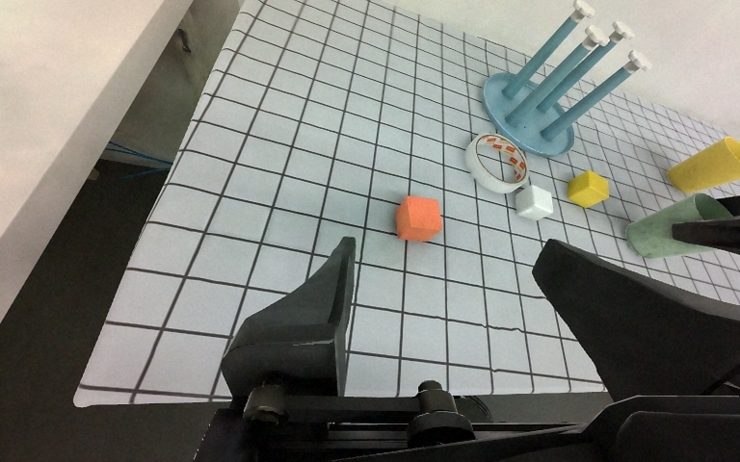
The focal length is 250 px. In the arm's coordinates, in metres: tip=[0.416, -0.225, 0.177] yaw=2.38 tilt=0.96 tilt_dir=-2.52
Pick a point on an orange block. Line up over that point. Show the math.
Orange block: pixel (416, 220)
Going straight down, the gripper lands at: (372, 296)
Gap right in the picture ≈ 0.035 m
Gap up in the picture ≈ 0.069 m
Picture right, in the arm's axes = (cos(yaw), sin(yaw)) = (cos(2.38), sin(2.38)) = (-0.724, 0.690)
Picture up, in the arm's axes = (-sin(yaw), cos(yaw)) = (-0.690, -0.724)
Move = gap right * picture right + gap up * picture up = 0.035 * (-0.724, 0.690) + 0.069 * (-0.690, -0.724) = (-0.073, -0.026) m
Target = tip + move = (0.416, -0.225) + (-0.073, -0.026) = (0.343, -0.251) m
Distance to move = sqrt((-0.073)^2 + (-0.026)^2) = 0.077 m
Lined up before the move (within 0.02 m)? 0.077 >= 0.02, so no
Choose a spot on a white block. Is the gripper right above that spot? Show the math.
White block: pixel (527, 202)
Going straight down, the gripper lands at: (372, 296)
Gap right in the picture ≈ 0.201 m
Gap up in the picture ≈ 0.125 m
Picture right, in the arm's axes = (cos(yaw), sin(yaw)) = (cos(2.38), sin(2.38)) = (-0.724, 0.690)
Picture up, in the arm's axes = (-sin(yaw), cos(yaw)) = (-0.690, -0.724)
Move = gap right * picture right + gap up * picture up = 0.201 * (-0.724, 0.690) + 0.125 * (-0.690, -0.724) = (-0.232, 0.048) m
Target = tip + move = (0.416, -0.225) + (-0.232, 0.048) = (0.184, -0.177) m
Distance to move = sqrt((-0.232)^2 + 0.048^2) = 0.237 m
Lined up (within 0.02 m)? 0.237 >= 0.02, so no
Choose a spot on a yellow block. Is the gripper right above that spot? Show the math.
Yellow block: pixel (593, 184)
Going straight down, the gripper lands at: (372, 296)
Gap right in the picture ≈ 0.311 m
Gap up in the picture ≈ 0.164 m
Picture right, in the arm's axes = (cos(yaw), sin(yaw)) = (cos(2.38), sin(2.38)) = (-0.724, 0.690)
Picture up, in the arm's axes = (-sin(yaw), cos(yaw)) = (-0.690, -0.724)
Move = gap right * picture right + gap up * picture up = 0.311 * (-0.724, 0.690) + 0.164 * (-0.690, -0.724) = (-0.338, 0.096) m
Target = tip + move = (0.416, -0.225) + (-0.338, 0.096) = (0.078, -0.129) m
Distance to move = sqrt((-0.338)^2 + 0.096^2) = 0.351 m
Lined up (within 0.02 m)? 0.351 >= 0.02, so no
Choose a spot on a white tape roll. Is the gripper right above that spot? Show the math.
White tape roll: pixel (491, 181)
Going straight down, the gripper lands at: (372, 296)
Gap right in the picture ≈ 0.157 m
Gap up in the picture ≈ 0.153 m
Picture right, in the arm's axes = (cos(yaw), sin(yaw)) = (cos(2.38), sin(2.38)) = (-0.724, 0.690)
Picture up, in the arm's axes = (-sin(yaw), cos(yaw)) = (-0.690, -0.724)
Move = gap right * picture right + gap up * picture up = 0.157 * (-0.724, 0.690) + 0.153 * (-0.690, -0.724) = (-0.219, -0.002) m
Target = tip + move = (0.416, -0.225) + (-0.219, -0.002) = (0.197, -0.227) m
Distance to move = sqrt((-0.219)^2 + (-0.002)^2) = 0.219 m
Lined up (within 0.02 m)? 0.219 >= 0.02, so no
